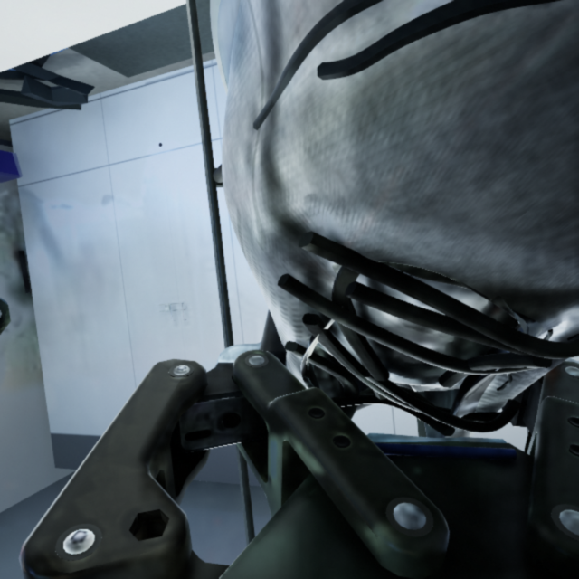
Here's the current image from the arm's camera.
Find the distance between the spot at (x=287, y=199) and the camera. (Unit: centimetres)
7.8cm.
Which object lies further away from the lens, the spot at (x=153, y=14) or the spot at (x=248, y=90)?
The spot at (x=153, y=14).
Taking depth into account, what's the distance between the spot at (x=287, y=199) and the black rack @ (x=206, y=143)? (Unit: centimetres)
28.2cm.
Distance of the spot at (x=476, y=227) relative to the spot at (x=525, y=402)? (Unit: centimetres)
8.9cm.
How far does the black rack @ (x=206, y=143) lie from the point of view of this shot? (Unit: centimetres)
33.7cm.
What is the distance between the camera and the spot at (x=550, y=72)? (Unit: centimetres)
3.8cm.
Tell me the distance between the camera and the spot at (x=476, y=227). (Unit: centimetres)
6.1cm.
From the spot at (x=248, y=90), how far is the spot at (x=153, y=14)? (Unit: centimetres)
56.5cm.
